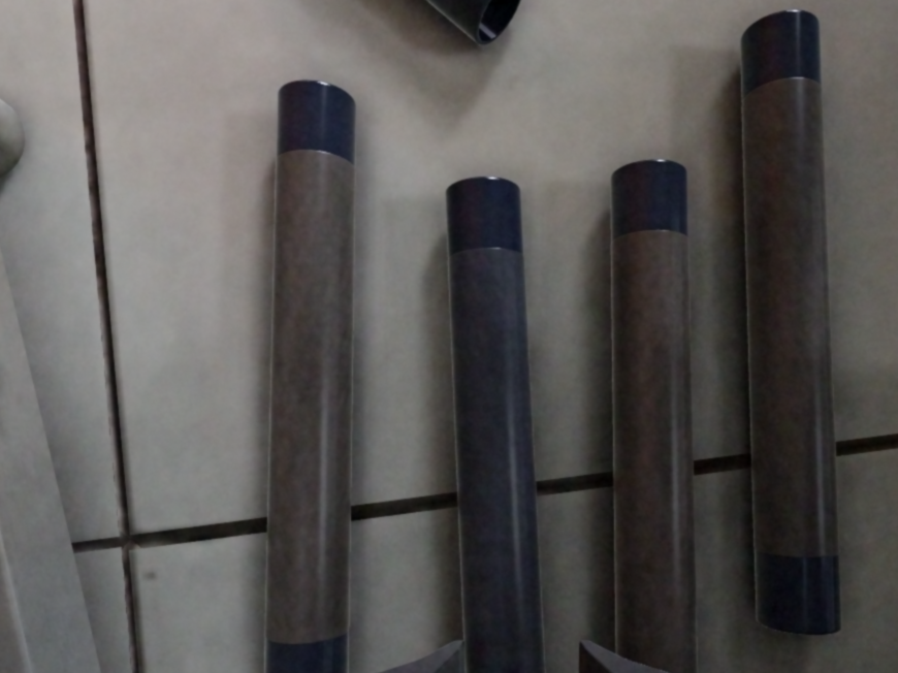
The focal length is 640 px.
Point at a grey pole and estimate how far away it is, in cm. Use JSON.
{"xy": [642, 299], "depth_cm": 19.1}
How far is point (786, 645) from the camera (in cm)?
20.7
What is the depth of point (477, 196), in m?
0.191
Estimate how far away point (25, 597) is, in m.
0.166
